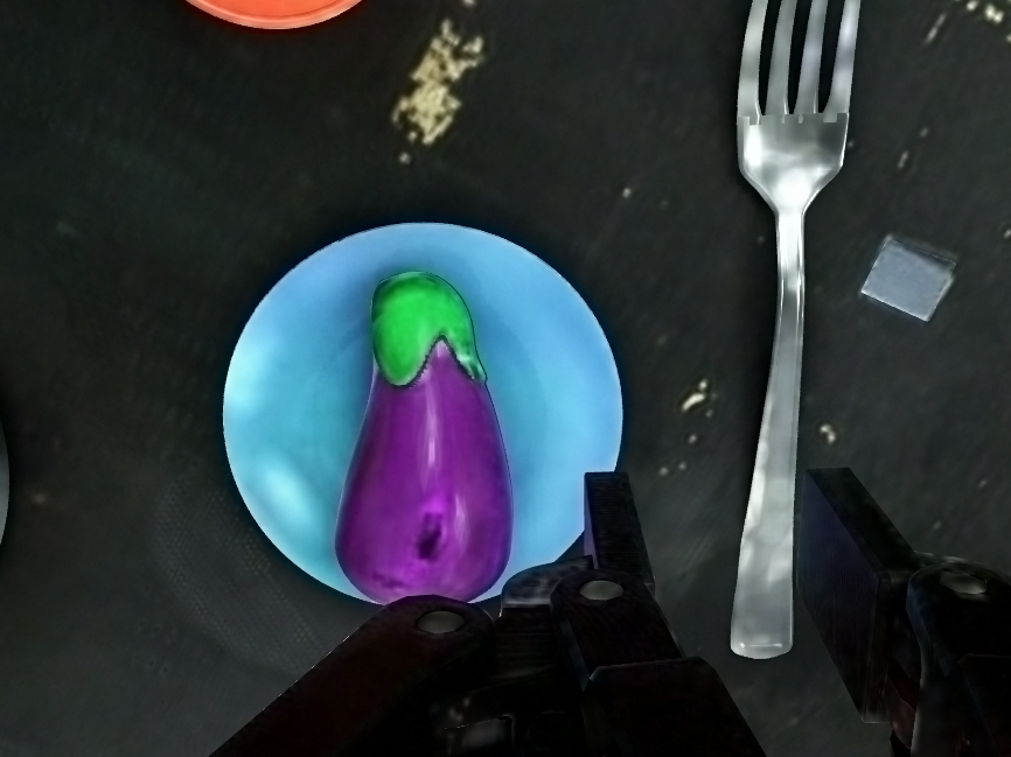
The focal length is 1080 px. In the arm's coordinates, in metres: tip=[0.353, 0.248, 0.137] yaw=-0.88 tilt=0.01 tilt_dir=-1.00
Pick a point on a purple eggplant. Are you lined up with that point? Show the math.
Purple eggplant: pixel (412, 469)
Spot straight below the gripper: (635, 347)
Error right in the image ~ -0.053 m
Error up in the image ~ -0.014 m
Image right, in the arm's axes = (cos(yaw), sin(yaw)) = (cos(-0.88), sin(-0.88)) = (0.637, -0.771)
Image up, in the arm's axes = (-sin(yaw), cos(yaw)) = (0.771, 0.637)
Move = error right * image right + error up * image up = -0.053 * (0.637, -0.771) + (-0.014) * (0.771, 0.637) = (-0.045, 0.032) m
New position = tip + move = (0.353, 0.248) + (-0.045, 0.032) = (0.308, 0.280) m
Length of the move = sqrt((-0.045)**2 + 0.032**2) = 0.055 m
Lined up (within 0.02 m)? 0.055 >= 0.02, so no
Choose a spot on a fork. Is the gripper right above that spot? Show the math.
Fork: pixel (804, 151)
Spot straight below the gripper: (635, 347)
Error right in the image ~ 0.038 m
Error up in the image ~ 0.048 m
Image right, in the arm's axes = (cos(yaw), sin(yaw)) = (cos(-0.88), sin(-0.88)) = (0.637, -0.771)
Image up, in the arm's axes = (-sin(yaw), cos(yaw)) = (0.771, 0.637)
Move = error right * image right + error up * image up = 0.038 * (0.637, -0.771) + 0.048 * (0.771, 0.637) = (0.061, 0.001) m
New position = tip + move = (0.353, 0.248) + (0.061, 0.001) = (0.414, 0.249) m
Length of the move = sqrt(0.061**2 + 0.001**2) = 0.061 m
Lined up (within 0.02 m)? 0.061 >= 0.02, so no
